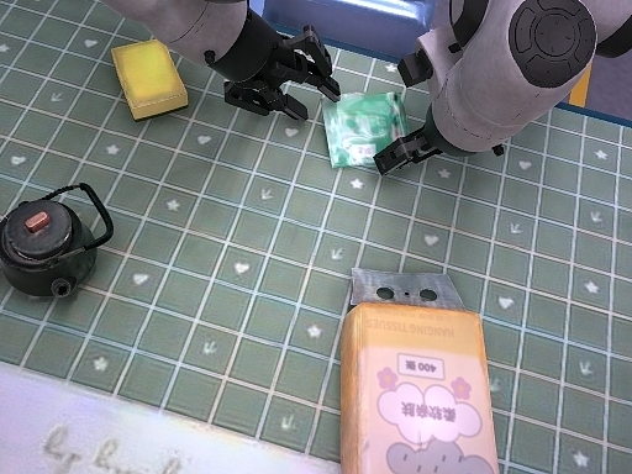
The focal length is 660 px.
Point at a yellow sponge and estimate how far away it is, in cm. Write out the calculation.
Position in the image: (147, 82)
Endpoints: (122, 87), (176, 69)
Size in pixels = √((176 - 122)² + (87 - 69)²) = 57 px
Real size ≈ 6.9 cm
Depth = focal length × real size / size in pixels = 660 × 6.9 / 57 = 79.9 cm
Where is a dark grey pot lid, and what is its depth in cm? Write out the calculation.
Position in the image: (30, 235)
Endpoints: (4, 229), (71, 229)
Size in pixels = 71 - 4 = 67 px
Real size ≈ 6.1 cm
Depth = focal length × real size / size in pixels = 660 × 6.1 / 67 = 60.1 cm
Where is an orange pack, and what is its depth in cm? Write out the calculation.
Position in the image: (422, 414)
Endpoints: (340, 370), (487, 370)
Size in pixels = 487 - 340 = 147 px
Real size ≈ 14.2 cm
Depth = focal length × real size / size in pixels = 660 × 14.2 / 147 = 63.8 cm
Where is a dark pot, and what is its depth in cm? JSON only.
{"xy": [79, 261], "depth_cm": 66.4}
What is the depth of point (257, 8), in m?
1.550
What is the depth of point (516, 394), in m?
0.689
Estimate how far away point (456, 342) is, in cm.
64.7
